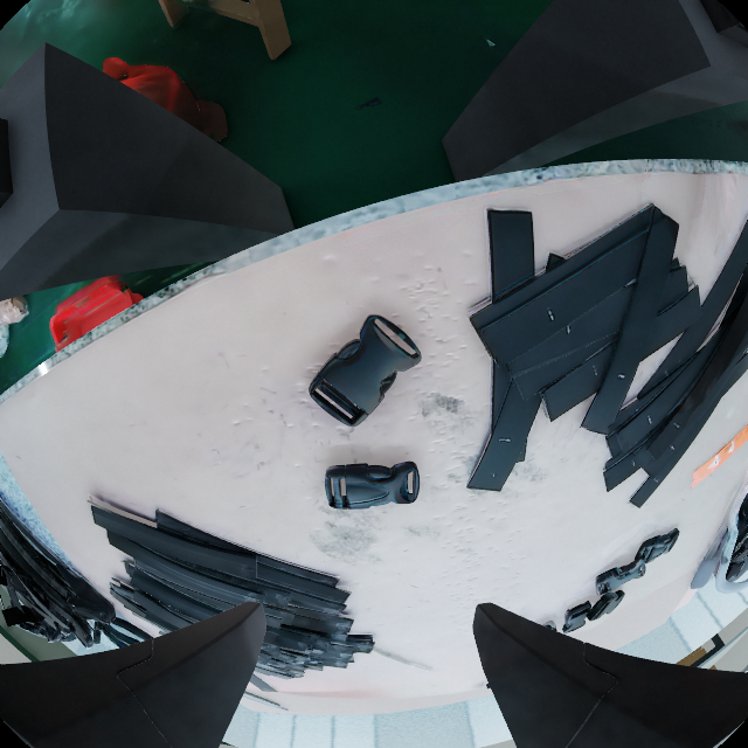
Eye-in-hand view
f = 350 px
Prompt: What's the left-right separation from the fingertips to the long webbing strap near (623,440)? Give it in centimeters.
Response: right 14.6 cm

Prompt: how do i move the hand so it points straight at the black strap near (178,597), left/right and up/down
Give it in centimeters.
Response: left 14.5 cm; down 10.8 cm

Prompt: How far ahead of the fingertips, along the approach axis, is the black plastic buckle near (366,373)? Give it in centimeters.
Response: 6.7 cm

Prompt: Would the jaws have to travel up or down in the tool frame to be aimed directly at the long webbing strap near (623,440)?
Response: up

